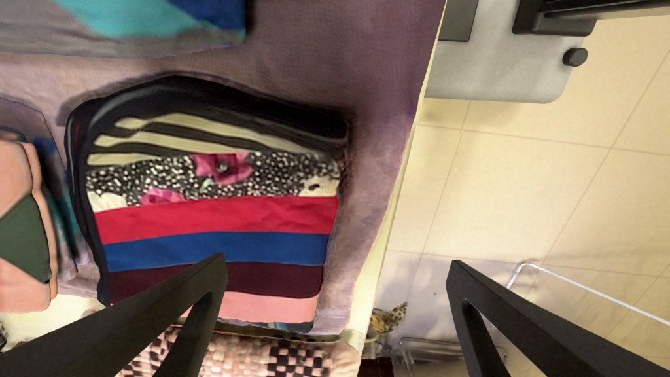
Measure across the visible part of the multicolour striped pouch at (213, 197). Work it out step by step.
Physical span ≈ 23.2 cm
Opposite edges: (67, 183), (338, 210)
Apparent span = √((338 − 67)² + (210 − 183)²) = 272 px
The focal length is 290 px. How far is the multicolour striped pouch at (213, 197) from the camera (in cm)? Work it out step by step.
Distance = focal length × physical span / apparent span = 290 × 23.2 / 272 = 24.7 cm
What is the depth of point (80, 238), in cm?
28.2
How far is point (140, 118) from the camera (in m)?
0.22
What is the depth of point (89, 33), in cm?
19.3
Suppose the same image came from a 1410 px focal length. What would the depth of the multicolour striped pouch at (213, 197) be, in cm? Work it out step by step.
Distance = focal length × physical span / apparent span = 1410 × 23.2 / 272 = 120.3 cm
